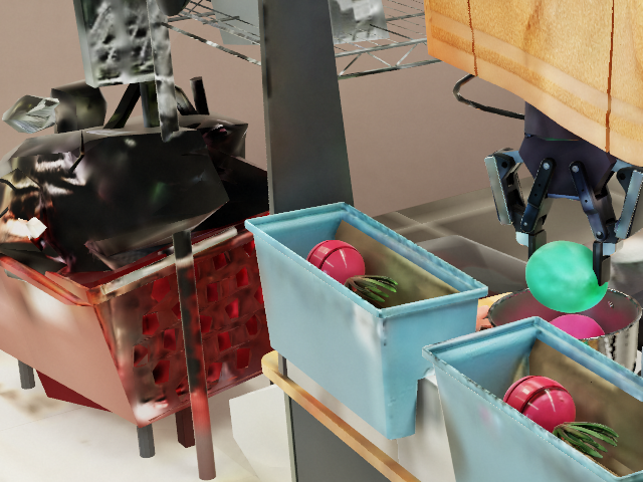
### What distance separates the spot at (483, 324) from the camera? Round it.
181 centimetres

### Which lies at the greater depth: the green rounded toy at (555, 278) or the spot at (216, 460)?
the spot at (216, 460)

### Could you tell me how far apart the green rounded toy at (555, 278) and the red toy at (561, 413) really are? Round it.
23 centimetres

